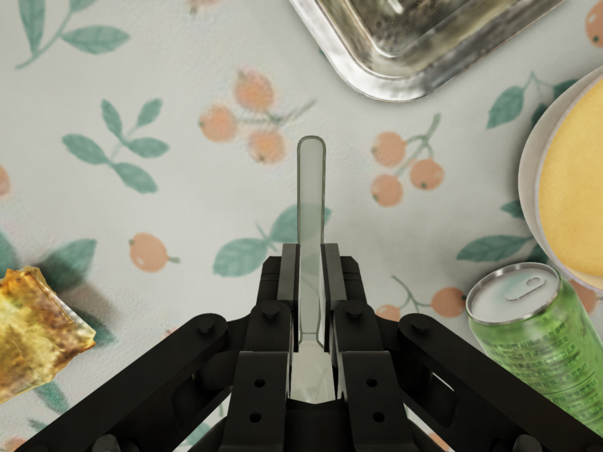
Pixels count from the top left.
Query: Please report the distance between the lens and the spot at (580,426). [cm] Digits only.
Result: 9.5
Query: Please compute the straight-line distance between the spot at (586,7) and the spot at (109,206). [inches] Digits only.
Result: 11.1
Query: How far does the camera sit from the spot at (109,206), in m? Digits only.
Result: 0.255
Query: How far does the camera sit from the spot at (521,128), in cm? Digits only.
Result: 24.1
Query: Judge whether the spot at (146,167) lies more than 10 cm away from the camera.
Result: yes
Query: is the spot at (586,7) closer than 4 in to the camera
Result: no
